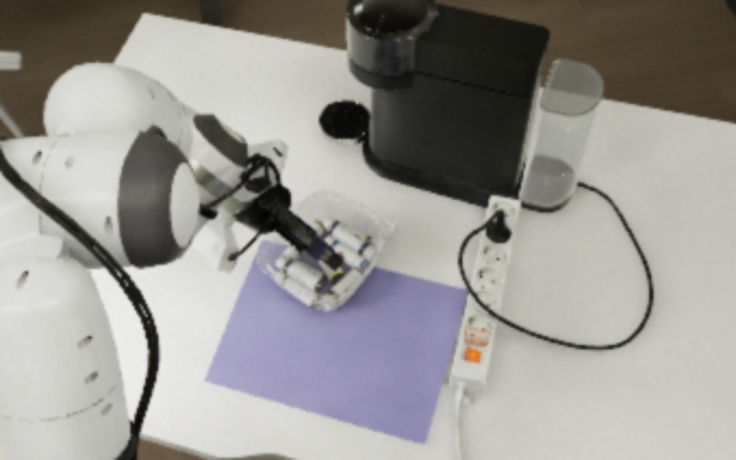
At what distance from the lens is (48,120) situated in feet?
2.75

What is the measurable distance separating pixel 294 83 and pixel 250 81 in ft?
0.26

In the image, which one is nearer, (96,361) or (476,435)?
(96,361)

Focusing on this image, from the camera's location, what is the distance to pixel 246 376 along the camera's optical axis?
1.43m

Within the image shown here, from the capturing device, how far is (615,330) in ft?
4.88

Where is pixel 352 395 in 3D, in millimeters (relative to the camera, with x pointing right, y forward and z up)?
(-23, 1416, -234)

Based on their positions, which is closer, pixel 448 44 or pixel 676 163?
pixel 448 44

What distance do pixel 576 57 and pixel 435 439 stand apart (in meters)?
1.71

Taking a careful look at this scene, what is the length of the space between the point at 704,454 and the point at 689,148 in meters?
0.53

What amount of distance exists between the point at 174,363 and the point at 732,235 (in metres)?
0.86

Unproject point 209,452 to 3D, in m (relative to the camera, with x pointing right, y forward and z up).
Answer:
(-0.219, 1.364, -0.308)

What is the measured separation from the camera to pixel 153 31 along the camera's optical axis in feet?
6.07

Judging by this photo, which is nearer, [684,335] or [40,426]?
[40,426]

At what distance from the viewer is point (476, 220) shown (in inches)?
62.93

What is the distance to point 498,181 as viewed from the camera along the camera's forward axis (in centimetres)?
159.6

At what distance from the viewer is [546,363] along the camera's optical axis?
1453 mm

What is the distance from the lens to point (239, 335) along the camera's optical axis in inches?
57.86
